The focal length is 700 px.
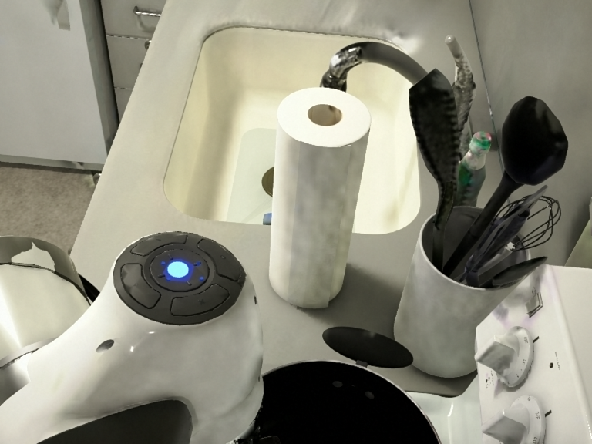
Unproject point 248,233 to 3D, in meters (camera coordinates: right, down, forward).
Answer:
(-0.068, 0.017, 1.011)

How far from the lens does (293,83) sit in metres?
1.47

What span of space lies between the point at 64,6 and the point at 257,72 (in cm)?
73.0

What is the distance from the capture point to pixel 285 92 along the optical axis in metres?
1.48

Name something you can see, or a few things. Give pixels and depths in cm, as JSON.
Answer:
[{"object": "black ladle", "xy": [539, 155], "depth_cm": 69.5}, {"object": "dark spoon", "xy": [520, 268], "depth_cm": 68.6}, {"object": "white paper towel roll", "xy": [316, 231], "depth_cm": 81.6}, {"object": "whisk", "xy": [502, 255], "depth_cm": 77.6}, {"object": "black spatula", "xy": [440, 153], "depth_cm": 77.8}]

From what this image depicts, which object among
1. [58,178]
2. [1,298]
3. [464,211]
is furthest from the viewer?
[58,178]

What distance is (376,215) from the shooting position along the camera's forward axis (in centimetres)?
130.9

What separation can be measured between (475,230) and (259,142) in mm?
718

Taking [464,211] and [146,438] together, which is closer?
[146,438]

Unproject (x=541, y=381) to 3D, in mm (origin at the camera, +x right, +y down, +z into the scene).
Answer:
(211, 137, 603)

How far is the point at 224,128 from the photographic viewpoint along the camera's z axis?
145.3 cm

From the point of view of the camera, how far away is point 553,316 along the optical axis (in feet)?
2.02

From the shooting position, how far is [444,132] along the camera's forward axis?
2.567ft

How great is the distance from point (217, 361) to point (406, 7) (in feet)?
4.03

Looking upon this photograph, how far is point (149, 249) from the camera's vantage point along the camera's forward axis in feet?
1.26

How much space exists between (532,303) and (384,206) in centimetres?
68.1

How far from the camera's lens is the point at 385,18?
1424 millimetres

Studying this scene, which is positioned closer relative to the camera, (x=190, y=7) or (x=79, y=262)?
(x=79, y=262)
